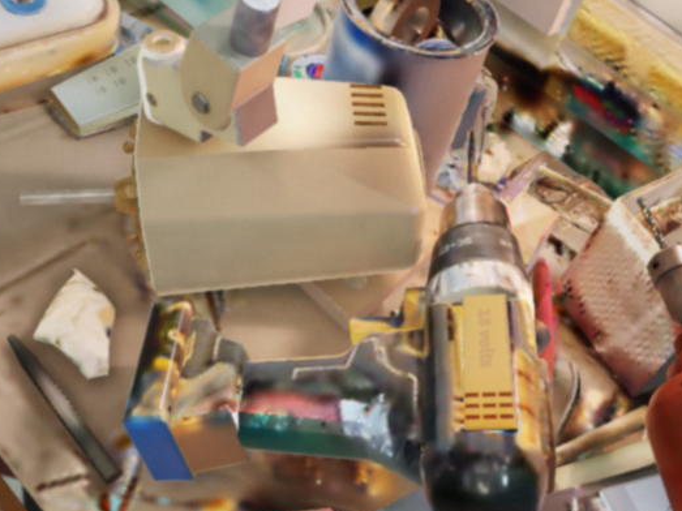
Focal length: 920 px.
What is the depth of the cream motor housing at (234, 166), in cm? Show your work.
True size: about 16.5 cm
Endpoints: (140, 93), (372, 273)
Size in the image = sqrt((372 - 140)^2 + (273 - 93)^2) = 294 px
Depth = focal length * true size / size in the image = 920 * 16.5 / 294 = 51.6 cm
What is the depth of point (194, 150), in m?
0.485
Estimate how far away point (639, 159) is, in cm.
66.3
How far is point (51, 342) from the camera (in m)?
0.516
